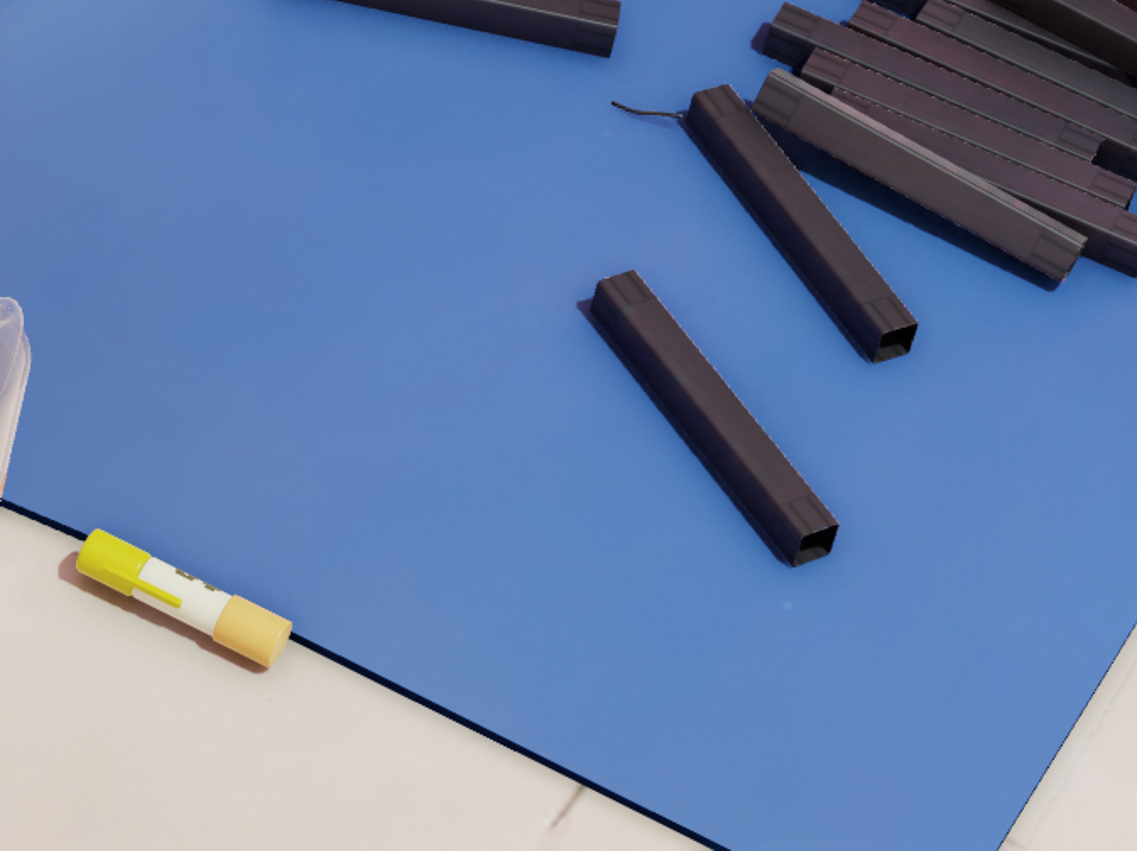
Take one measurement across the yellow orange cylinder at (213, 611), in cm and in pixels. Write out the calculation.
Actual span: about 6.8 cm
Edges: (138, 574), (283, 646)
Apparent span = sqrt((283 - 138)^2 + (646 - 574)^2) = 162 px
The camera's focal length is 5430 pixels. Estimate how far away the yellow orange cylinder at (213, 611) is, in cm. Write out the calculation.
Depth = focal length * actual span / apparent span = 5430 * 6.8 / 162 = 227.9 cm
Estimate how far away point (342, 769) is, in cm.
224.4
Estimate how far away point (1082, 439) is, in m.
2.482
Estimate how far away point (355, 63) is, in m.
2.561
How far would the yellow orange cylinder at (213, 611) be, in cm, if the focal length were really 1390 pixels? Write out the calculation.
Depth = focal length * actual span / apparent span = 1390 * 6.8 / 162 = 58.3 cm
